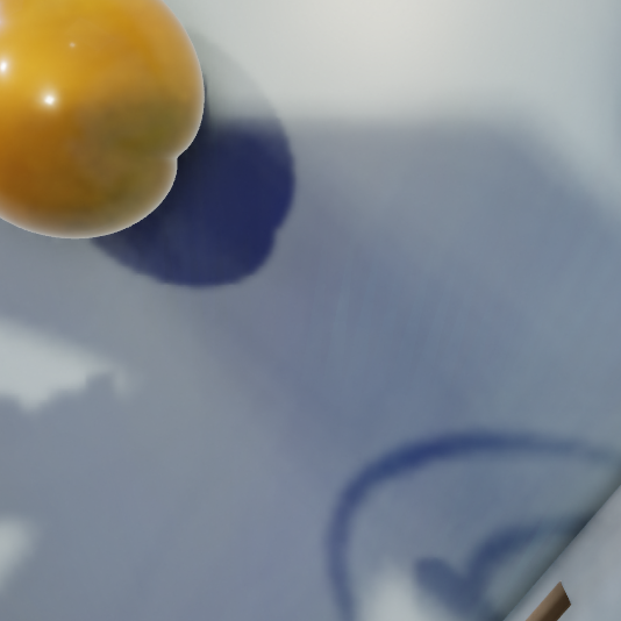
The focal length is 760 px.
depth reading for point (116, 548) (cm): 23.7
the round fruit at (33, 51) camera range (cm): 14.3
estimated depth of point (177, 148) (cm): 16.8
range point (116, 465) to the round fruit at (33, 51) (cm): 12.9
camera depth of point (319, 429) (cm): 22.4
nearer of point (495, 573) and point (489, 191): point (489, 191)
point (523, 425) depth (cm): 22.3
